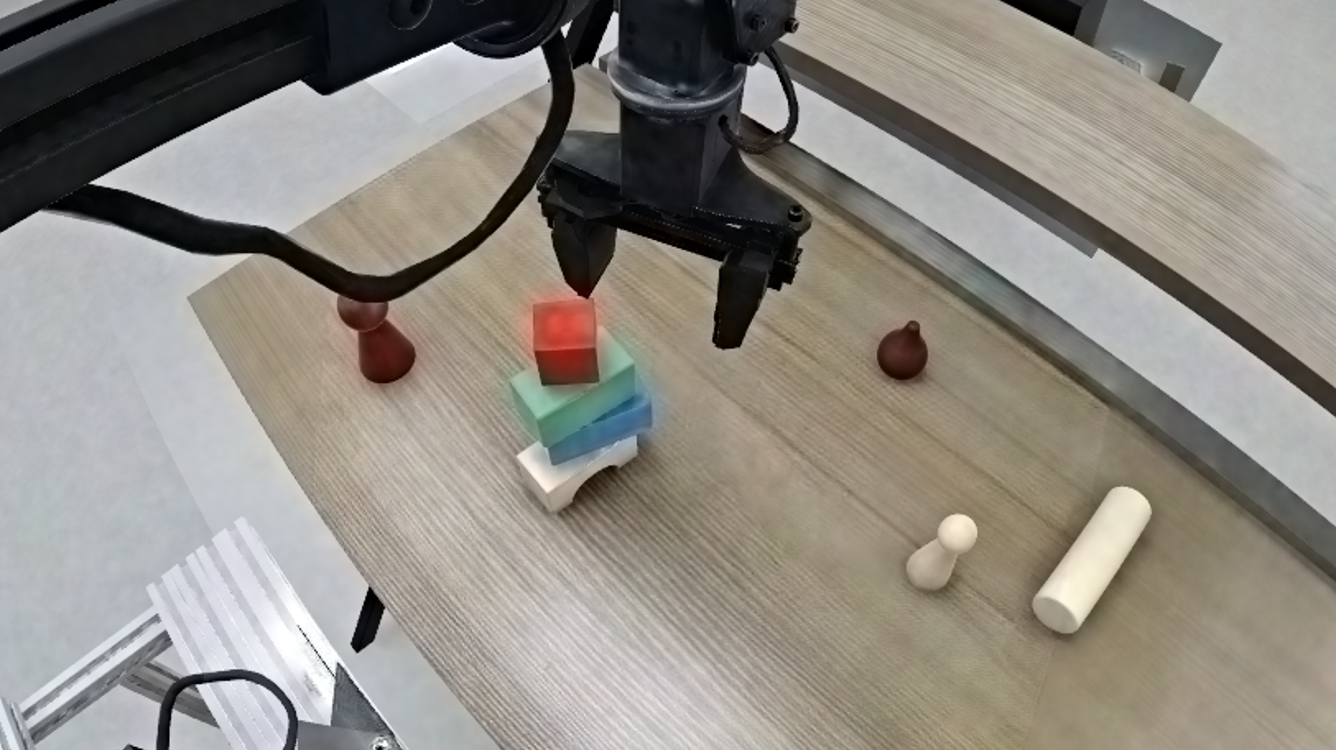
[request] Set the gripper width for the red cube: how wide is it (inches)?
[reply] 1 inch
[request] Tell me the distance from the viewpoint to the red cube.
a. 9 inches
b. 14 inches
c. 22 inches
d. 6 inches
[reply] b
